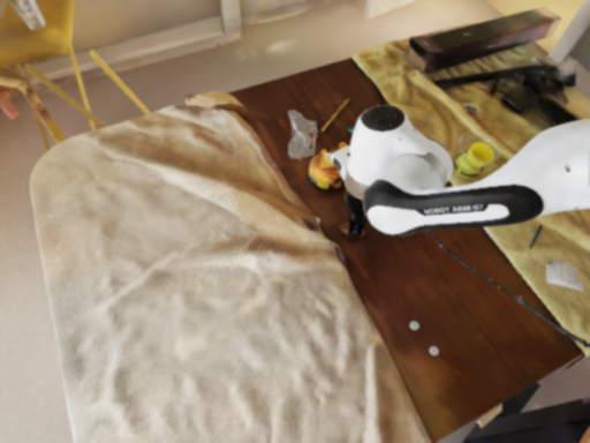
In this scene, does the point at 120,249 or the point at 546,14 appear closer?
the point at 120,249

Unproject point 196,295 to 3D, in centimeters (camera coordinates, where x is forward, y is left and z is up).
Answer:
(87.2, 20.8, -15.7)

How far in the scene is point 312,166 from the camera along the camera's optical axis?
1.017 metres

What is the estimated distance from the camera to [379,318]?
2.846 feet

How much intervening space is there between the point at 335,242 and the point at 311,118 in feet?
1.320

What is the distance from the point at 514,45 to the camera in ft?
4.452

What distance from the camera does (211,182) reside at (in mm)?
989

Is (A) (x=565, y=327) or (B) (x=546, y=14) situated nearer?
(A) (x=565, y=327)

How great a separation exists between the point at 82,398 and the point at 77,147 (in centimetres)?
62.7

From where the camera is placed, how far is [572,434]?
0.906m

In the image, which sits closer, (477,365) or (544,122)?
(477,365)

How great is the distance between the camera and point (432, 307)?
0.885 meters

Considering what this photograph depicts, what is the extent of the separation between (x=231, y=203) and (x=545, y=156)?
26.13 inches

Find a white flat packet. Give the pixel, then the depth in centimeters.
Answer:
[568,275], 92.9 centimeters

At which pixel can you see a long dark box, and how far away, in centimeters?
(468, 38), 126.4 centimeters

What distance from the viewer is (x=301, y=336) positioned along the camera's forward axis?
2.727 ft

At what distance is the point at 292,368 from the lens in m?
0.799

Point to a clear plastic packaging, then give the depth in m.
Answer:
(300, 149), 1.069 m

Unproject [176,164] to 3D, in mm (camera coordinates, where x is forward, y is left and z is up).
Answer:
(1047, 300, 145)

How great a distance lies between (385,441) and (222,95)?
0.928m
